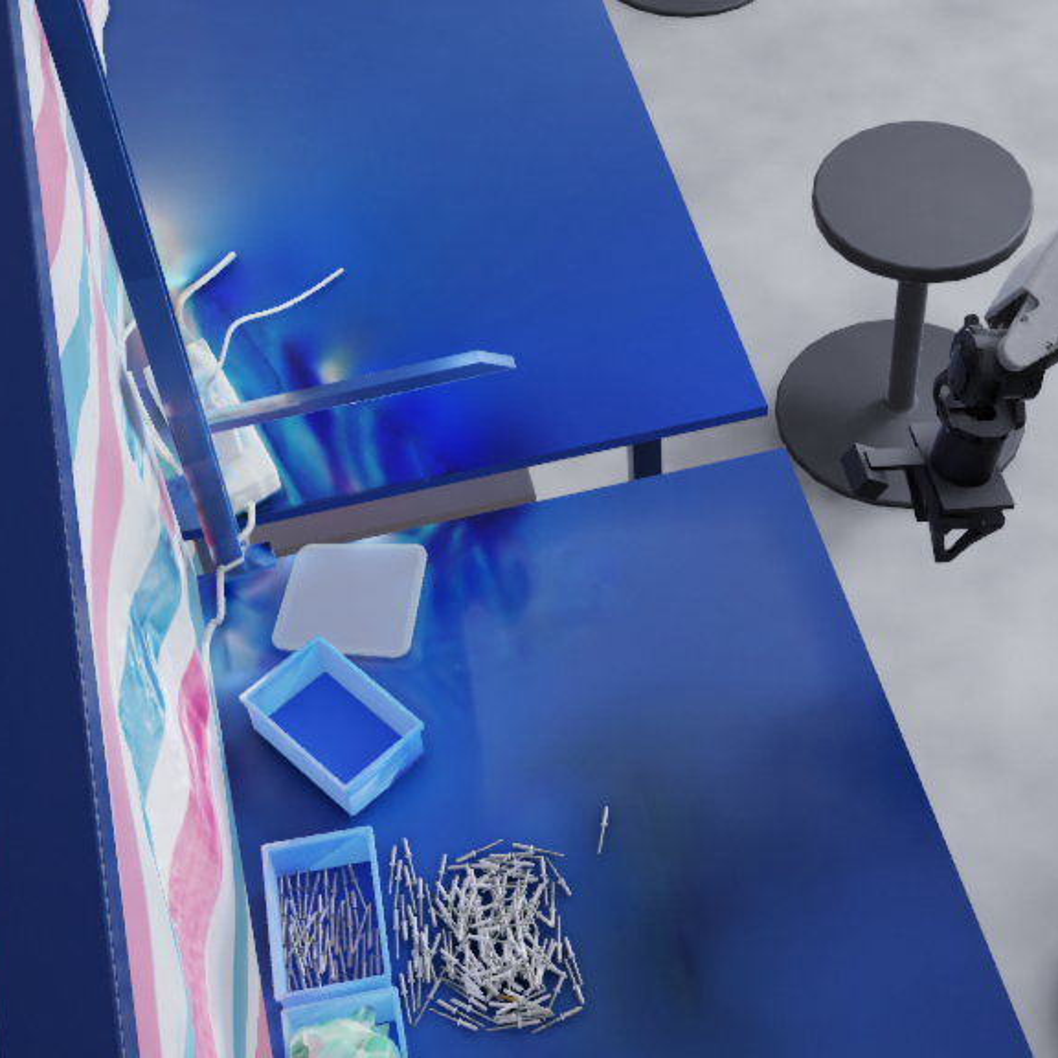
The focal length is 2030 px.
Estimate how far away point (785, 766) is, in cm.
183.0
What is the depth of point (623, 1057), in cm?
166.0
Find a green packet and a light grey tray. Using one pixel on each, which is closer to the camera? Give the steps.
Green packet: at (355, 1029), depth ≈ 161.9 cm
Light grey tray: at (362, 588), depth ≈ 196.0 cm
Compare the depths: 161.9 < 196.0
Closer to the camera: green packet
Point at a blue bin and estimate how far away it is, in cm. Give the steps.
Position in the image: (344, 708)
Edges: (275, 668), (397, 778)
Size in the image = √((397 - 275)² + (778 - 668)²) = 164 px
Physical size ≈ 15.2 cm
Depth = focal length × physical size / size in the image = 2030 × 15.2 / 164 = 188.1 cm
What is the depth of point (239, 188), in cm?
232.8
